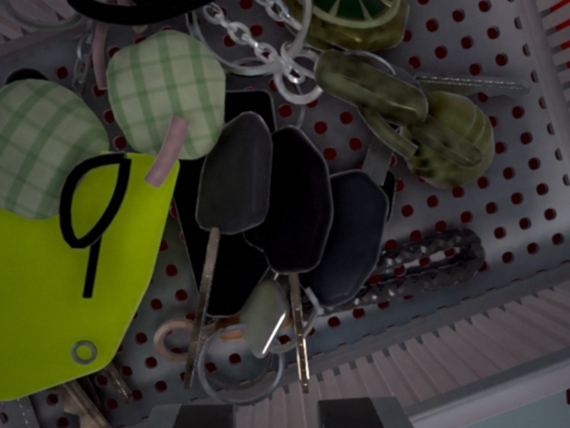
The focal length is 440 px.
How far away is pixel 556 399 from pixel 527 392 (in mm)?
850

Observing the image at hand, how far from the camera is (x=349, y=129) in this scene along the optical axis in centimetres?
14.7

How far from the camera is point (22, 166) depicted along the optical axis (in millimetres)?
106

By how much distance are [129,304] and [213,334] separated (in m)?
0.028

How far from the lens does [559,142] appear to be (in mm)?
150

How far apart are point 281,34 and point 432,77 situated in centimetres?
5.0

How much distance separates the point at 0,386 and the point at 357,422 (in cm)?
10.2

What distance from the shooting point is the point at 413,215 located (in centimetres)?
15.1

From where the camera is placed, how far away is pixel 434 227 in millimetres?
151

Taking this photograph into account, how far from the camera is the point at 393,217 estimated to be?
0.493ft

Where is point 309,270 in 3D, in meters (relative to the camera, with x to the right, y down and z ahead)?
(0.007, 0.016, 0.126)

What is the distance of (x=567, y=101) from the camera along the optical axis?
0.144 meters

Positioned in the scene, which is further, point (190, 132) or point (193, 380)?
point (193, 380)

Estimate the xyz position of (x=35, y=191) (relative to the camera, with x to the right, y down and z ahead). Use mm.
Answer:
(-61, -5, 108)

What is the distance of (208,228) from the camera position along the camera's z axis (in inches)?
5.00

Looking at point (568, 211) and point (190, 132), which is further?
point (568, 211)

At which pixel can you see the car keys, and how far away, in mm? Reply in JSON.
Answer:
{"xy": [279, 213], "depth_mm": 126}

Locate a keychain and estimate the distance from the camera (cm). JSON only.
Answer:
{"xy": [169, 93], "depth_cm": 10.9}
